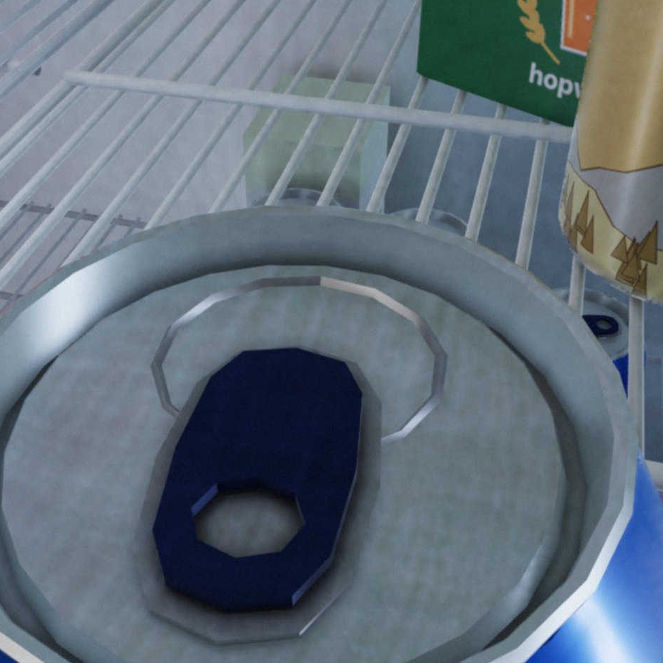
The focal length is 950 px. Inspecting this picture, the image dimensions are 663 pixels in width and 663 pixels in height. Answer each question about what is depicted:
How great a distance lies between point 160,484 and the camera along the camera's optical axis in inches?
2.85

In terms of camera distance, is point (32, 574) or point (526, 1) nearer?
point (32, 574)

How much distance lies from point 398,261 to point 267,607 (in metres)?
0.041

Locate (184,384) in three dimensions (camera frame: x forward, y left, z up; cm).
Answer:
(8.1, 1.3, -0.4)

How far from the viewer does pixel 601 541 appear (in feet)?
0.211

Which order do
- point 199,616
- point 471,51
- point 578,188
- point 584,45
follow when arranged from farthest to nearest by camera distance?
point 471,51 > point 584,45 > point 578,188 > point 199,616

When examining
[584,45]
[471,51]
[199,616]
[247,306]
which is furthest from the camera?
[471,51]

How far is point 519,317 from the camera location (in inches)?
3.41

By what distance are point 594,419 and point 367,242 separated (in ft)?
0.096

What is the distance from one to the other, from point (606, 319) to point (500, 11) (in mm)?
194

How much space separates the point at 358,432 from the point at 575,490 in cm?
1.8

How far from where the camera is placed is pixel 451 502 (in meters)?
0.072

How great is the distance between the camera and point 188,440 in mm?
74

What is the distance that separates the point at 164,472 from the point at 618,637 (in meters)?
0.034

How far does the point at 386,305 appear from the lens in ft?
0.292

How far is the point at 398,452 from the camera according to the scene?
0.075 m

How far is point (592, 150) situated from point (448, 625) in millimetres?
195

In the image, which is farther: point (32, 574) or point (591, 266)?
point (591, 266)

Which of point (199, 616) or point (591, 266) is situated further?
point (591, 266)

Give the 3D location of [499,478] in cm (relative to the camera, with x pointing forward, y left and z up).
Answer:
(7.3, -1.3, -1.1)

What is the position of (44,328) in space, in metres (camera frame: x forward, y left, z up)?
(0.086, 0.026, 0.000)

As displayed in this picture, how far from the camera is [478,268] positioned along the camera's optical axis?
0.089 metres

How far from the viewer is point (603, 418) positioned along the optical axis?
74 mm
